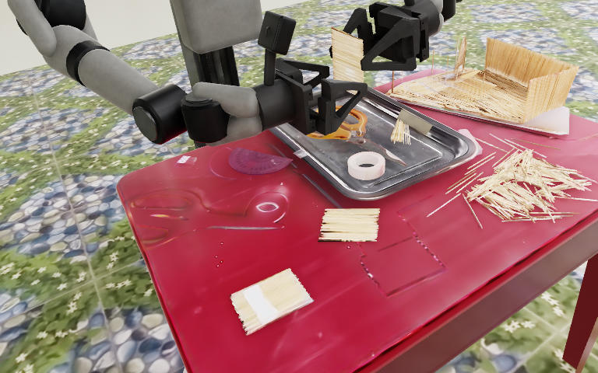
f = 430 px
Prompt: Please report the distance between the lens and the flat stick panel at x=344, y=52.
1: 34 cm
2: 58 cm
3: 99 cm
Response: 2

Prompt: Tell me how far into the scene the surface at x=409, y=22 sits, measured from the camera.
1: 34 cm
2: 54 cm
3: 86 cm
Response: 2

Prompt: Can you estimate how far the tape roll at x=356, y=173 is from the stick model house at x=499, y=92?
1: 7 cm
2: 20 cm
3: 12 cm
4: 33 cm
Response: 4

Prompt: Please tell me the depth of the surface at x=332, y=169 as seen from the camera.
1: 43 cm
2: 60 cm
3: 30 cm
Response: 2

